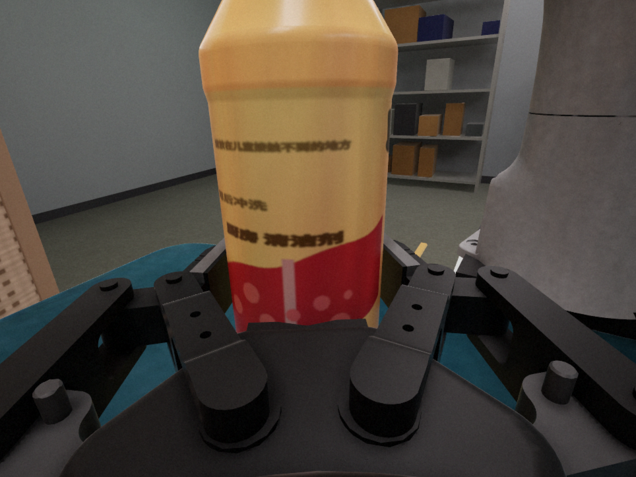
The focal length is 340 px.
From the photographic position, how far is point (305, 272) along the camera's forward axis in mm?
99

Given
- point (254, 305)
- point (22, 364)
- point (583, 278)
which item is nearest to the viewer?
point (22, 364)

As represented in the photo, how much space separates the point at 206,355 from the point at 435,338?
47mm

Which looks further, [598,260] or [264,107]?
[598,260]

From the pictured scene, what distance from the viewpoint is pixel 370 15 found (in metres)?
0.085

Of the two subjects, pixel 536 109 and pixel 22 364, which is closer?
pixel 22 364

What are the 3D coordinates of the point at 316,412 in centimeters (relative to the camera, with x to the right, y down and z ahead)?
(0.0, 3.2, 6.2)

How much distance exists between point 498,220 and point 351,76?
27.2 centimetres

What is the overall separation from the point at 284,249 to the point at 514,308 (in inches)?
2.51

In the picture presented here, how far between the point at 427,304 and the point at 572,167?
0.234 meters

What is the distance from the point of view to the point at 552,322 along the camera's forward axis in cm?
8.4

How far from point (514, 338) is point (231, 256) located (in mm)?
86

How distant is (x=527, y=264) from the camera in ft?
0.917

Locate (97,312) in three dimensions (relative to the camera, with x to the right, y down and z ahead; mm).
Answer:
(-60, 20, 90)

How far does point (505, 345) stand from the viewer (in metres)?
0.105

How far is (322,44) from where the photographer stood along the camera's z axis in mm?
78

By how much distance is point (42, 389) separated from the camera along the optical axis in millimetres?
66

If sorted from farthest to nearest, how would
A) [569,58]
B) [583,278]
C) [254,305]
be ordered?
1. [583,278]
2. [569,58]
3. [254,305]

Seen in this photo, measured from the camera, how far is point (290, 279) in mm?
100

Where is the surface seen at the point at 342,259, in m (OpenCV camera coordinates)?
(0.007, 0.006, 0.101)

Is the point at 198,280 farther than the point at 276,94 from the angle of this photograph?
Yes

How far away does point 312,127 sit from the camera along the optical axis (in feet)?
0.278

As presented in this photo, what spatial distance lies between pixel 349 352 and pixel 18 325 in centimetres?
33.5
